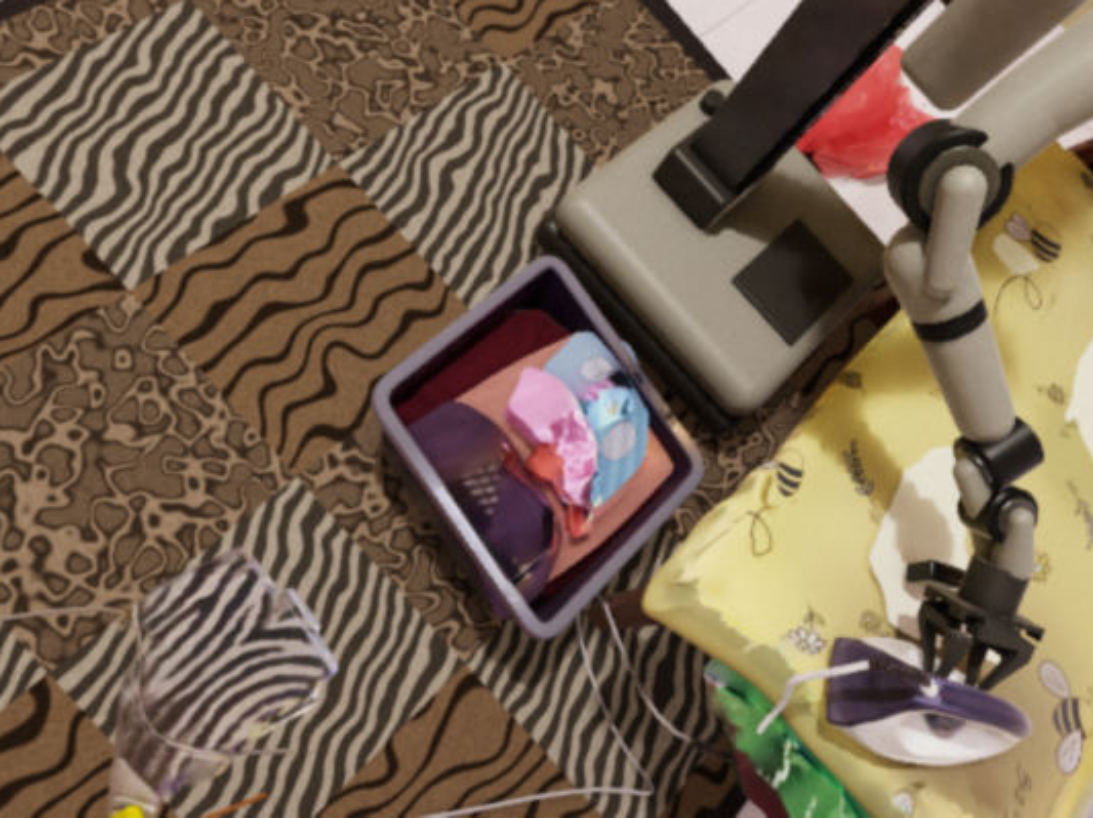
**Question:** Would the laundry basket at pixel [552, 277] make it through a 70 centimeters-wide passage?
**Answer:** Yes.

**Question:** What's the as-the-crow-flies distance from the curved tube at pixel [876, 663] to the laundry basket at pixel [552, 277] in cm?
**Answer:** About 72.8 centimeters.

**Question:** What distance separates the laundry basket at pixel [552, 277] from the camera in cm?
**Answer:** About 126.5 centimeters.

